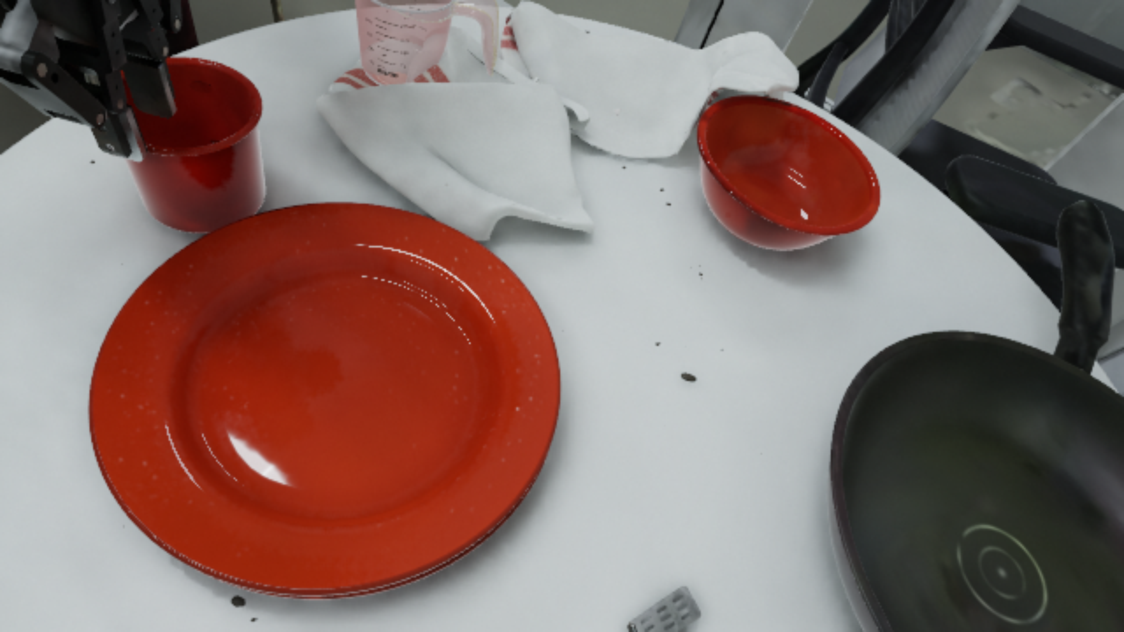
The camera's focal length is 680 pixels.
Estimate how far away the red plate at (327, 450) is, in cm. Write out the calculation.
Actual size ≈ 25.4 cm
Edge pixels: (90, 399), (560, 399)
Size in the image = 560 − 90 = 470 px
Distance = focal length × actual size ÷ size in the image = 680 × 25.4 ÷ 470 = 36.7 cm
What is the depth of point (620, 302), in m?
0.521
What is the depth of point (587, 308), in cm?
51.1
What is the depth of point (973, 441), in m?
0.518
